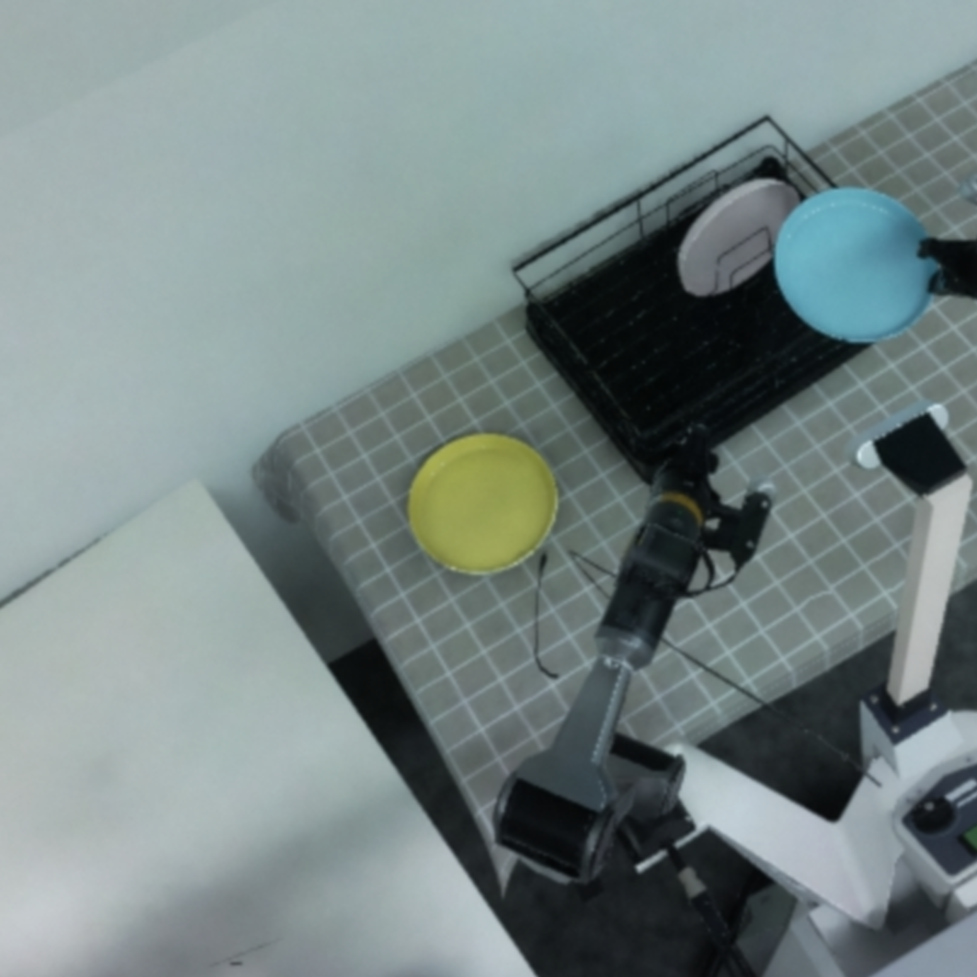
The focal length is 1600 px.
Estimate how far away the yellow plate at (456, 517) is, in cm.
198.1
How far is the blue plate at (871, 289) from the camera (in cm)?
188.4
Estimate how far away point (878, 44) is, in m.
2.103
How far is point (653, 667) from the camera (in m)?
1.844
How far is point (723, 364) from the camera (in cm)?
202.7
